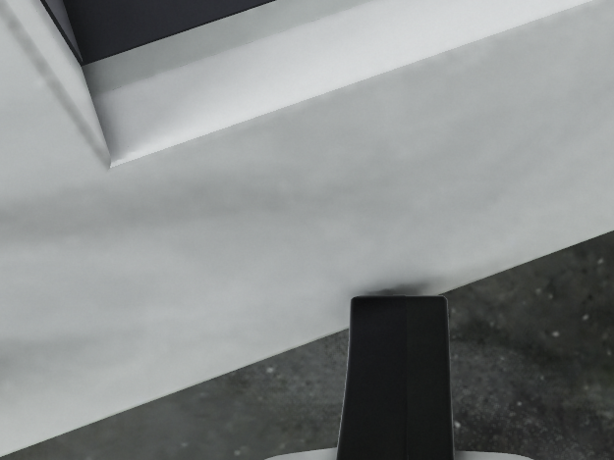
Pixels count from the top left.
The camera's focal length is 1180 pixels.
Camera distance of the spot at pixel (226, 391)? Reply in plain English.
Relative to the camera, the spot at pixel (226, 391) sits at a depth of 62.5 cm.

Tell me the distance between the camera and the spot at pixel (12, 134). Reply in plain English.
The distance between the lens and the spot at pixel (12, 134) is 8.2 cm.

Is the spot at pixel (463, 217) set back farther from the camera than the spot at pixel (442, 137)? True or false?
True

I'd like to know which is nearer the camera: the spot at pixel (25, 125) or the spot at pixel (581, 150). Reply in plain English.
Between the spot at pixel (581, 150) and the spot at pixel (25, 125), the nearer to the camera turns out to be the spot at pixel (25, 125).

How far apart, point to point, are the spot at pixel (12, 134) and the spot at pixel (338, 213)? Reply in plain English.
Straight-line distance, the spot at pixel (12, 134) to the spot at pixel (338, 213): 4.0 cm.

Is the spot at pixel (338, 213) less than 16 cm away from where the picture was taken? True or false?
True

